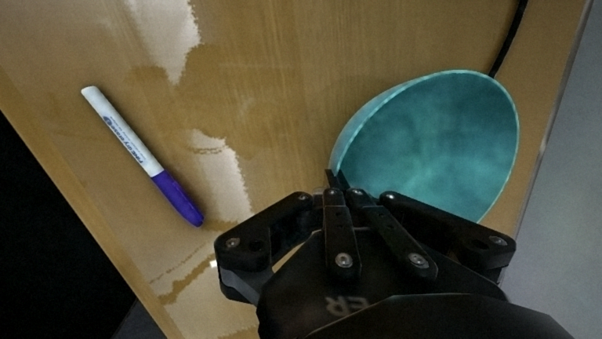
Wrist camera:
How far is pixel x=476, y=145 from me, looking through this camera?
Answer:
approx. 0.210 metres
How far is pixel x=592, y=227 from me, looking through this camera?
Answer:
approx. 0.287 metres
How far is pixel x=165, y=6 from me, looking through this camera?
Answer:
approx. 0.152 metres
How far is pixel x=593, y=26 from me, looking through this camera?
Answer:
approx. 0.246 metres
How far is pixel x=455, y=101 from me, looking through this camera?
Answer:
approx. 0.194 metres
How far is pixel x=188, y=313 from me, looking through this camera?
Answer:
approx. 0.264 metres
